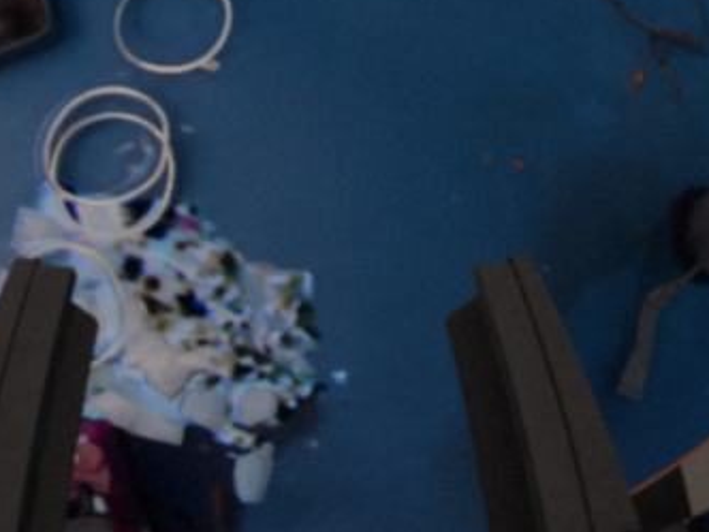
### Pixel x=528, y=458 is less than 20 cm from camera, true? True or false?
true

### So how far is pixel x=24, y=396 from pixel x=84, y=338?
2.6 cm

### what is distance of pixel x=35, y=357 to the camera
7.1 cm

### What's the range from the camera to pixel x=24, y=396?
6.6 cm

### Tell me the distance from the viewpoint to pixel x=507, y=511.
8.4 cm

### What depth does the camera see pixel x=509, y=280 at?
9.6 cm

### How far is pixel x=84, y=338 from me, looking through this camera?
9.2 cm

